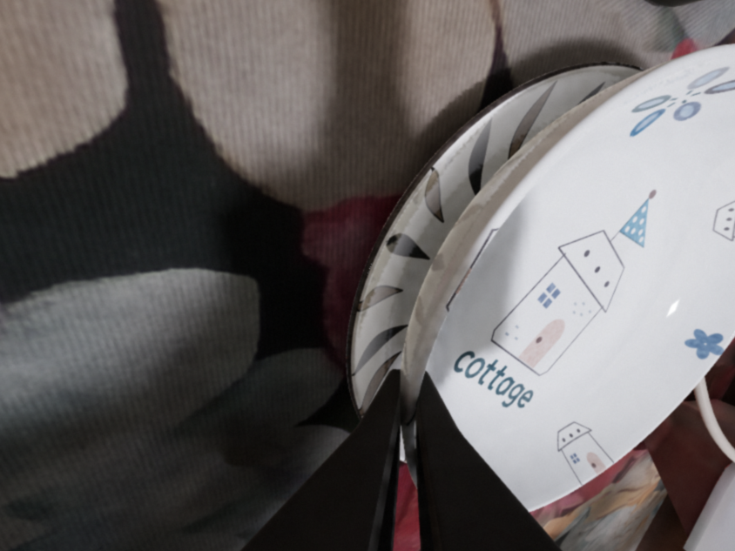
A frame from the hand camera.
<question>Relative to the camera, is the white cottage plate located at column 557, row 312 farther off than the point at column 306, row 450? Return a boolean.</question>
<answer>False</answer>
<question>How far does the point at column 517, row 77 lie from the point of view of this shot? Tell me briefly.</question>
<answer>About 12.5 cm.</answer>
<question>Has the point at column 347, row 199 got more than 30 cm of space between it and the camera? Return a boolean.</question>
<answer>False</answer>
<question>How do the point at column 65, row 111 and the point at column 501, row 496 compare, which is closer to the camera? Answer in a sentence.</question>
<answer>The point at column 501, row 496 is closer to the camera.</answer>
<question>which is deeper the point at column 305, row 411 or the point at column 377, row 194
Answer in a sentence.</question>
<answer>That would be the point at column 305, row 411.</answer>
<question>Straight-line distance, the point at column 306, row 450 to the point at column 305, row 411? Tell me briefly.</question>
<answer>Somewhere around 2.7 cm.</answer>
